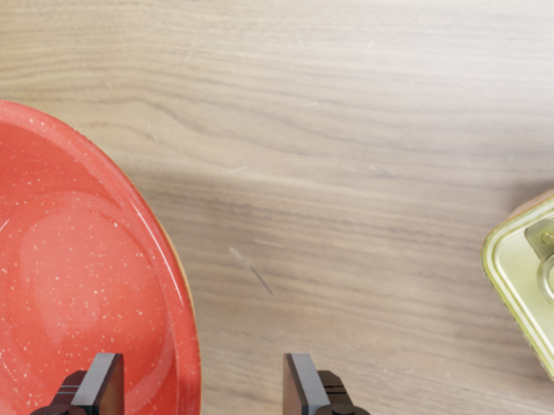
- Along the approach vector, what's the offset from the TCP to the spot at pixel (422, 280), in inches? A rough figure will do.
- 7 in.
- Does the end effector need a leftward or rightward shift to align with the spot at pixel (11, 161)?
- Left.
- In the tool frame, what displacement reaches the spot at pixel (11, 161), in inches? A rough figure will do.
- Left 3 in, then up 2 in, then forward 3 in.
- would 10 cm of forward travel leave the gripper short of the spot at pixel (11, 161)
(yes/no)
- No.
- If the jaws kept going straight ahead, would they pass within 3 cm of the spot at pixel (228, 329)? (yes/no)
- No.
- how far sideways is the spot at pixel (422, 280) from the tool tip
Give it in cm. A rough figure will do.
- Right 11 cm.
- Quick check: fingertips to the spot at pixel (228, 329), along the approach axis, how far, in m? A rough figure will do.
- 0.24 m.
